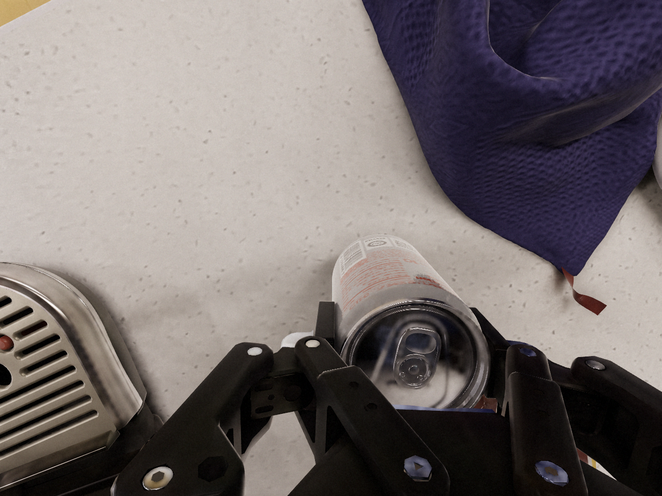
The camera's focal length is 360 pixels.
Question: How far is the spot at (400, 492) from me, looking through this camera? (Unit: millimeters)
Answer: It's about 64 mm away.

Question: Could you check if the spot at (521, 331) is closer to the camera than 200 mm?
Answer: no

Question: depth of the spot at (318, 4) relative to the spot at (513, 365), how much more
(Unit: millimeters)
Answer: That's about 107 mm.

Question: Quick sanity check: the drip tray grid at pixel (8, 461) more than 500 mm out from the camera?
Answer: no

